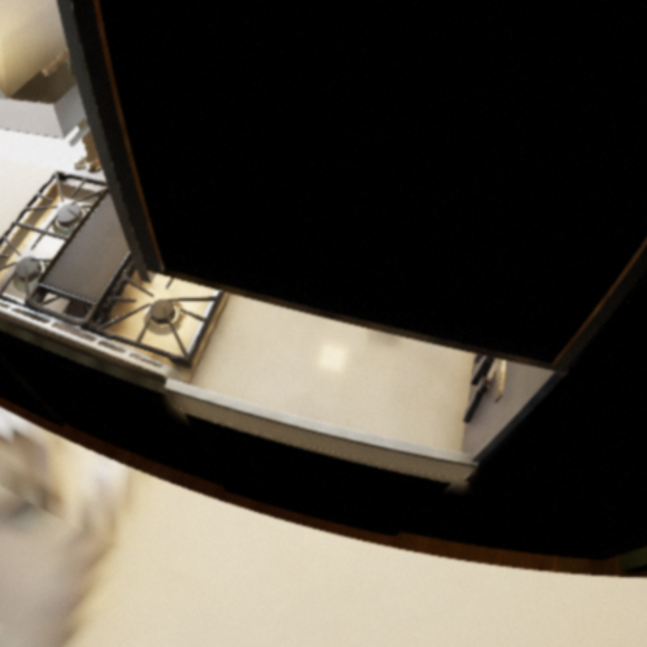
| the surface at <550, 87>/the surface at <117, 276> farther from lens | The surface at <117, 276> |
| the black griddle plate seen at <98, 231> range from camera | 1343 mm |
| the surface at <576, 500> camera distance | 1167 mm |
| depth reading for the surface at <83, 362> | 1241 mm |
| measured depth of the surface at <397, 169> | 451 mm |
